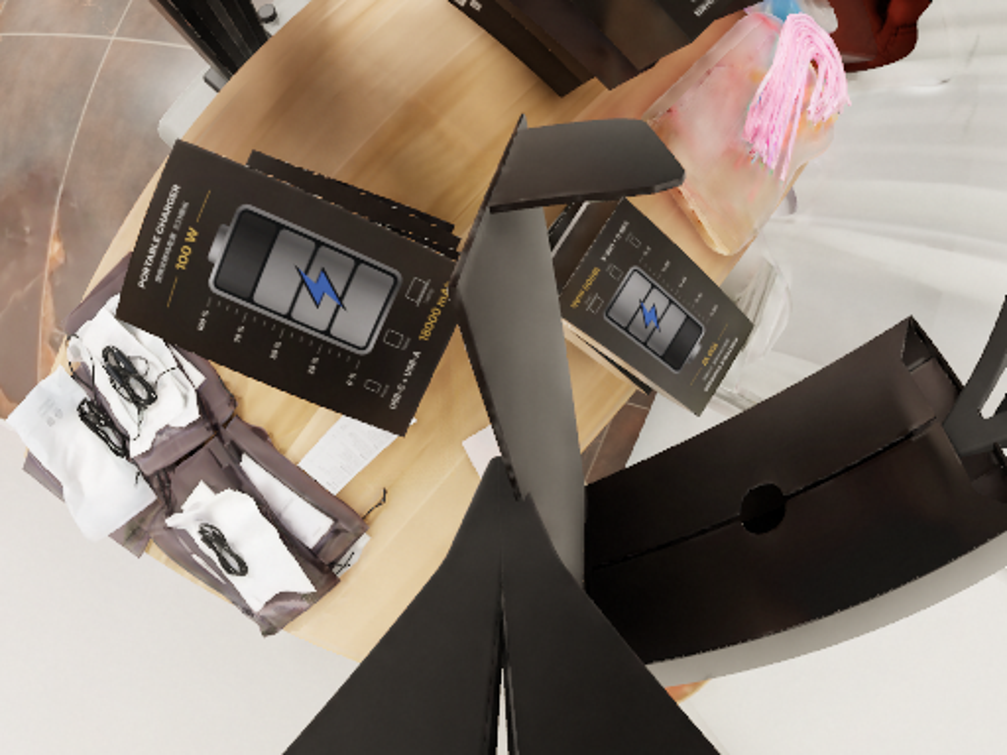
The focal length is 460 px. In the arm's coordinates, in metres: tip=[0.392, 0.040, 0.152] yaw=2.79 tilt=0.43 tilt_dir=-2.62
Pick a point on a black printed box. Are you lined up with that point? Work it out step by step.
Black printed box: at (325, 335)
Going straight down, the gripper lands at: (417, 326)
Offset right in the picture ≈ -0.048 m
Offset up in the picture ≈ 0.000 m
Picture right, in the arm's axes = (cos(yaw), sin(yaw)) = (cos(2.79), sin(2.79)) = (-0.939, 0.344)
Picture up, in the arm's axes = (-sin(yaw), cos(yaw)) = (-0.344, -0.939)
Move = offset right · picture right + offset up · picture up = -0.048 · (-0.939, 0.344) + 0.000 · (-0.344, -0.939) = (0.045, -0.017) m
Target = tip + move = (0.392, 0.040) + (0.045, -0.017) = (0.437, 0.023) m
Distance to move = √(0.045² + (-0.017)²) = 0.048 m
Lined up (within 0.02 m)? 0.048 ≥ 0.02, so no
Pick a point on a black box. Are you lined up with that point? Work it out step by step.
Black box: at (823, 533)
Going straight down, the gripper lands at: (417, 326)
Offset right in the picture ≈ 0.110 m
Offset up in the picture ≈ -0.042 m
Picture right, in the arm's axes = (cos(yaw), sin(yaw)) = (cos(2.79), sin(2.79)) = (-0.939, 0.344)
Picture up, in the arm's axes = (-sin(yaw), cos(yaw)) = (-0.344, -0.939)
Move = offset right · picture right + offset up · picture up = 0.110 · (-0.939, 0.344) + (-0.042) · (-0.344, -0.939) = (-0.089, 0.077) m
Target = tip + move = (0.392, 0.040) + (-0.089, 0.077) = (0.303, 0.117) m
Distance to move = √((-0.089)² + 0.077²) = 0.118 m
Lined up (within 0.02 m)? 0.118 ≥ 0.02, so no
